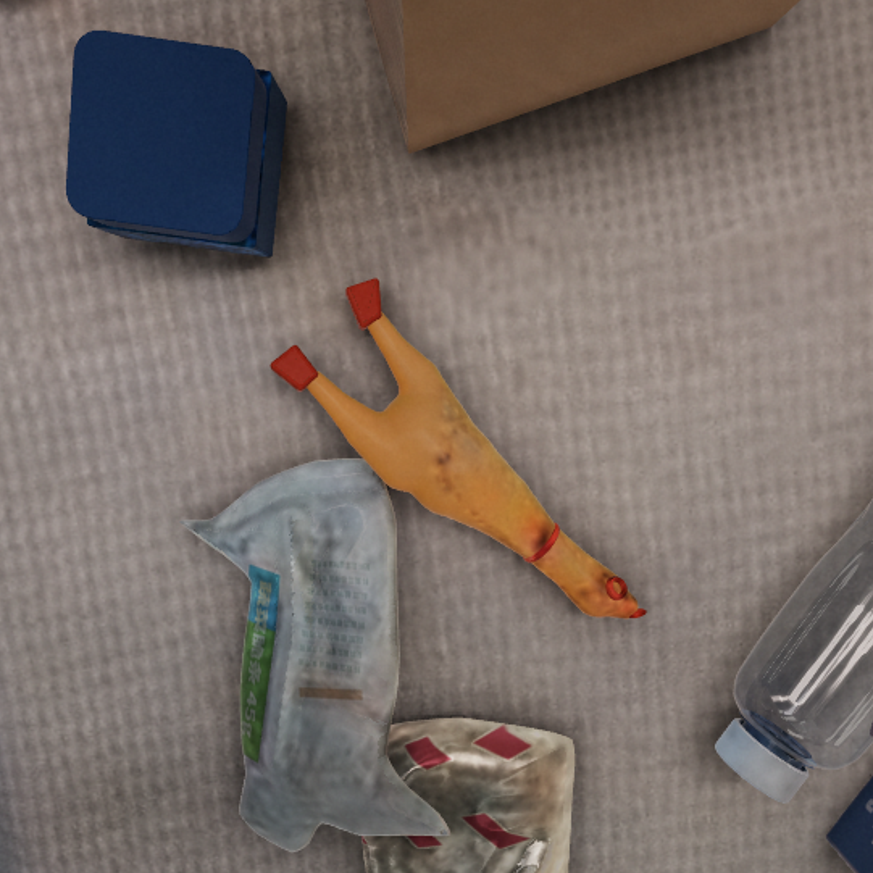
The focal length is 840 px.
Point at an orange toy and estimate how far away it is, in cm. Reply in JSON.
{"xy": [430, 449], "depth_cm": 33.5}
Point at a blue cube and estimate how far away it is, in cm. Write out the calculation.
Location: (181, 120)
Edge pixels: (69, 128), (282, 156)
Size in the image = sqrt((282 - 69)^2 + (156 - 128)^2) = 215 px
Actual size ≈ 8.1 cm
Distance = focal length * actual size / size in the image = 840 * 8.1 / 215 = 31.6 cm
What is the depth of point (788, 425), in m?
0.37
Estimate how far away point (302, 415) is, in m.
0.37
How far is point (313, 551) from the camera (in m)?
0.35
